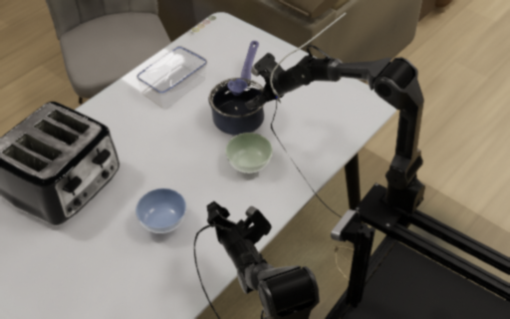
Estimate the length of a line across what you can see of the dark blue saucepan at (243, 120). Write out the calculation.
Actual span ~ 15.0 cm
Opposite edges: (212, 118), (262, 122)
Span in the image = sqrt((262 - 212)**2 + (122 - 118)**2) = 50 px
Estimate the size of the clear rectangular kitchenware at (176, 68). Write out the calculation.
Actual span ~ 20.9 cm
Opposite edges: (145, 90), (198, 54)
Span in the image = sqrt((198 - 145)**2 + (90 - 54)**2) = 64 px
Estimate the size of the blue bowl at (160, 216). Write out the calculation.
Actual span ~ 13.2 cm
Opposite edges: (135, 210), (186, 210)
Span in the image = 186 - 135 = 51 px
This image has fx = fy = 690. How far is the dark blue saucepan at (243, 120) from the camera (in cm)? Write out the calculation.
Depth = focal length * actual span / span in the image = 690 * 15.0 / 50 = 207.0 cm
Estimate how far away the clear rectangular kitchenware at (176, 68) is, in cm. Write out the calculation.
Depth = focal length * actual span / span in the image = 690 * 20.9 / 64 = 225.3 cm
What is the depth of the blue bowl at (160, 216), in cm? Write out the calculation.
Depth = focal length * actual span / span in the image = 690 * 13.2 / 51 = 178.6 cm
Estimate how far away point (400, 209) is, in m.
1.84
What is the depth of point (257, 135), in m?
1.96
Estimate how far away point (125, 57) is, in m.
2.71
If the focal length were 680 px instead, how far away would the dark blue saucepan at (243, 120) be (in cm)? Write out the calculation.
Depth = focal length * actual span / span in the image = 680 * 15.0 / 50 = 204.0 cm
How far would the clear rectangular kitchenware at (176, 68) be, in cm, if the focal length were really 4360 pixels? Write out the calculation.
Depth = focal length * actual span / span in the image = 4360 * 20.9 / 64 = 1423.8 cm
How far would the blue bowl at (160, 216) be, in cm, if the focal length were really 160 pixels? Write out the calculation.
Depth = focal length * actual span / span in the image = 160 * 13.2 / 51 = 41.4 cm
